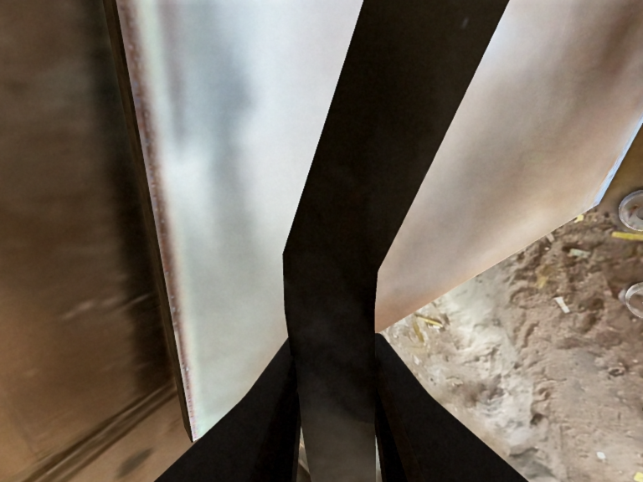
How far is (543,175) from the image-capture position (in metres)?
0.462

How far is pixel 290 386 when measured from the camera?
0.083 meters

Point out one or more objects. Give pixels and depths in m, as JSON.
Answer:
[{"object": "long black strip", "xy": [419, 96], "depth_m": 0.061}]

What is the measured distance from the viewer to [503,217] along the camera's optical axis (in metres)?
0.443

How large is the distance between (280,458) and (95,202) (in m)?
0.159

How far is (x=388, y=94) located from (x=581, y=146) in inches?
22.44

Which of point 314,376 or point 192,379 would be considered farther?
point 192,379

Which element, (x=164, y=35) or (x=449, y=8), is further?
(x=164, y=35)

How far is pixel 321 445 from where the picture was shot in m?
0.106

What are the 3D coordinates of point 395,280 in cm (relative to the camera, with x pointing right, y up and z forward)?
(7.1, -3.8, 34.7)

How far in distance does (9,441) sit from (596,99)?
0.645 metres

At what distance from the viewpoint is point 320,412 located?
0.099 meters

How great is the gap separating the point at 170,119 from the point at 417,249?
254mm

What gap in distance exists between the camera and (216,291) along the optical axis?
216 mm

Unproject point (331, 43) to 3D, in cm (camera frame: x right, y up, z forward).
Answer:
(0.5, 10.2, 18.7)

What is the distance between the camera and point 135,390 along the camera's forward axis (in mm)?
258

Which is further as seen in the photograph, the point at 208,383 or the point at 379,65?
the point at 208,383

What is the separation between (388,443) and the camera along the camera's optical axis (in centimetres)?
8.9
